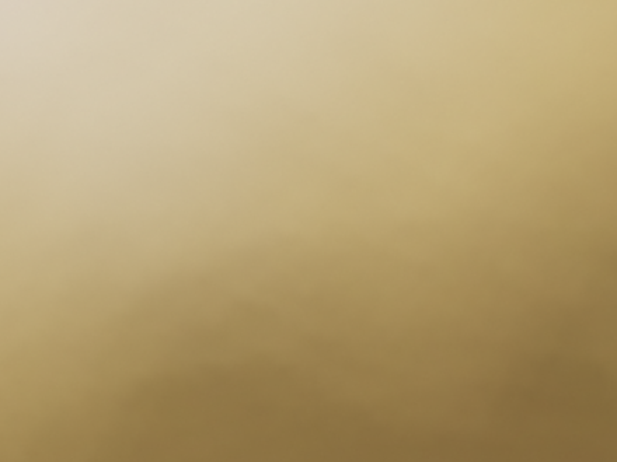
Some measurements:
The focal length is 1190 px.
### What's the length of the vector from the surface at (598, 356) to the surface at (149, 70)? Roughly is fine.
Roughly 6 centimetres.

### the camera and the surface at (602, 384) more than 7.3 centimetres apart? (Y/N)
Y

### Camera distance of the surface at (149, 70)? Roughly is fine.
Depth: 12 centimetres.

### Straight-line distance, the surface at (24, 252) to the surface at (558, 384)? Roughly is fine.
Best guess: 6 centimetres.

